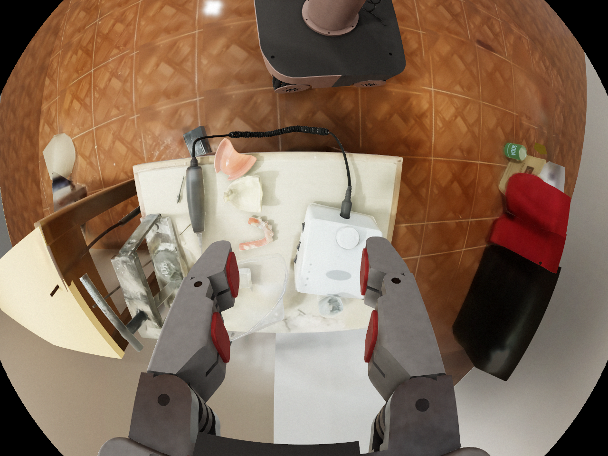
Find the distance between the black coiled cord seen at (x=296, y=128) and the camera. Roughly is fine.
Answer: 41 centimeters
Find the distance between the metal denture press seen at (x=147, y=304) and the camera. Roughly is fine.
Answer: 28 centimeters
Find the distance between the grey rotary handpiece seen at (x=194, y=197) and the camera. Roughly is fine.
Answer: 32 centimeters
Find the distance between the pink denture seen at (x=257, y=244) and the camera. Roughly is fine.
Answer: 38 centimeters
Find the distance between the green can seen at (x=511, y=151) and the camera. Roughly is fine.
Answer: 91 centimeters
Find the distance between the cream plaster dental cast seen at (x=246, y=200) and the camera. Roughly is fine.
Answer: 34 centimeters
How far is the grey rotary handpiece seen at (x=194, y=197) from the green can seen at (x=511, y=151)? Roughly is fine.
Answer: 158 centimeters
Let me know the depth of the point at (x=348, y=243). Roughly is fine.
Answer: 31 centimeters
